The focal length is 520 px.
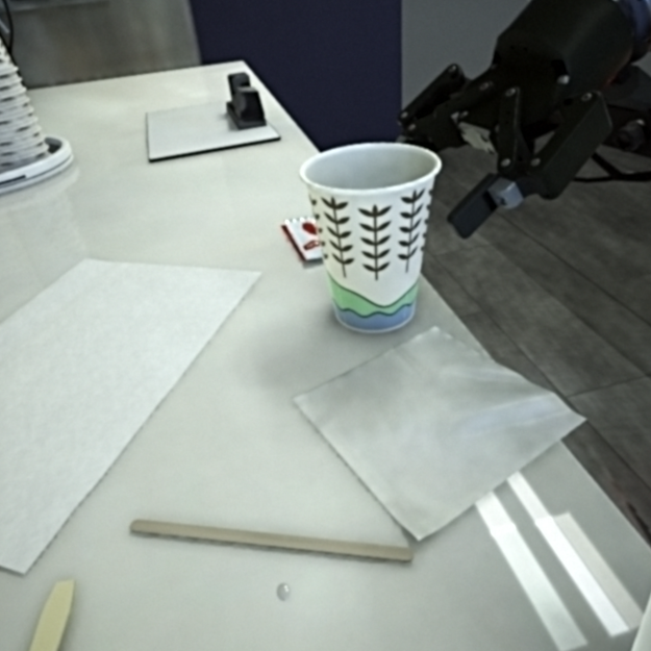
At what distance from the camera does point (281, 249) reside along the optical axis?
1.620 ft

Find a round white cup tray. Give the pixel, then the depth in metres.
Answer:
(6,180), 0.695 metres

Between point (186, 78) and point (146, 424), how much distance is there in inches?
48.77

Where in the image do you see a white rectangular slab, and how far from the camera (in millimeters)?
(179, 130), 870 millimeters

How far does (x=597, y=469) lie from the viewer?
1323 mm

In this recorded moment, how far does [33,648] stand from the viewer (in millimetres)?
212

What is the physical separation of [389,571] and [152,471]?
14.0cm

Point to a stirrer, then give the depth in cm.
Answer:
[316, 546], 24.0 cm

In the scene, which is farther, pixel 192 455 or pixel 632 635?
pixel 192 455

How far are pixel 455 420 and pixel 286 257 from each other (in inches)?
9.63

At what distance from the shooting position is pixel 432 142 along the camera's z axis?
386mm

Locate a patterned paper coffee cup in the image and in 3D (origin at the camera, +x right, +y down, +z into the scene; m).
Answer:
(380, 290), at (0.037, -0.024, 0.346)

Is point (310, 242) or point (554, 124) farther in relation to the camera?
point (310, 242)

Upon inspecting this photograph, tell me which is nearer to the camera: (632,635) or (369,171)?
(632,635)

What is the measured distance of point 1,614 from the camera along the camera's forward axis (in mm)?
229

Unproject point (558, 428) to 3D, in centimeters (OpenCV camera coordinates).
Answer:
(12.9, 5.7, 28.5)

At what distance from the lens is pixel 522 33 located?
32.2 cm

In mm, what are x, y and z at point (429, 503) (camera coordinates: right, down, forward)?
(51, 88, 254)

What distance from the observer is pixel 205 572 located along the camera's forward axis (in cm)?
23.7

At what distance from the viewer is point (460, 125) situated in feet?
1.171

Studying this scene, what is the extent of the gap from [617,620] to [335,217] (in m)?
0.242

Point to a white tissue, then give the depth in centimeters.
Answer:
(452, 446), 28.2 centimeters

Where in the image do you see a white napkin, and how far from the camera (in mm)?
(93, 324), 411 mm
